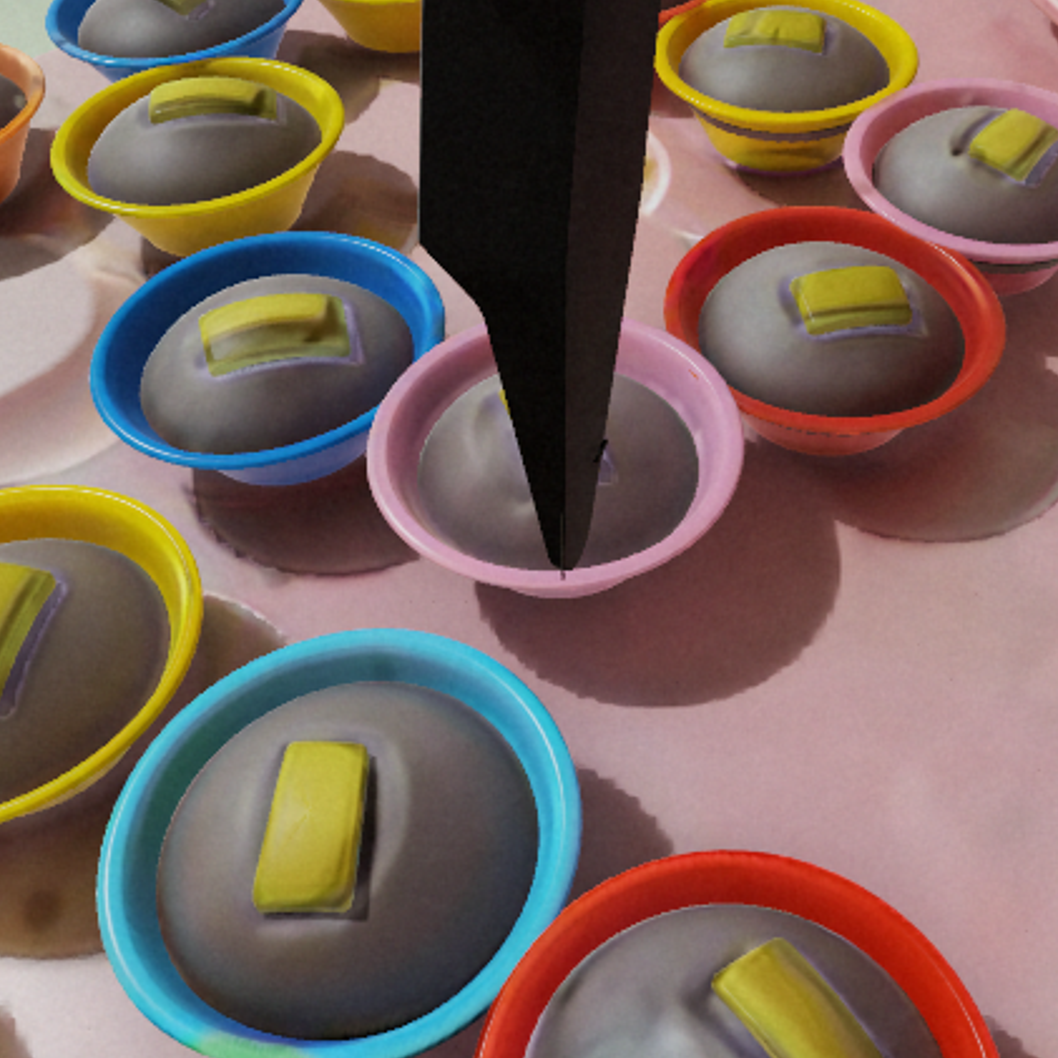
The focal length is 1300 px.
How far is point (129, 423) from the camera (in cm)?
27.7
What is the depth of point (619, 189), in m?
0.110
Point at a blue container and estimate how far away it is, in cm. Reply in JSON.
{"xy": [126, 28], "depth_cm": 38.5}
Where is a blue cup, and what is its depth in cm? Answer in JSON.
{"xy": [239, 262], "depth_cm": 31.7}
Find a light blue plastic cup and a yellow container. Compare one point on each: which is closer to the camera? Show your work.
Light blue plastic cup: pixel (353, 657), depth ≈ 23.5 cm
Yellow container: pixel (56, 516), depth ≈ 26.3 cm
Comparison: 23.5 < 26.3
Answer: light blue plastic cup
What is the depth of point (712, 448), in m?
0.274
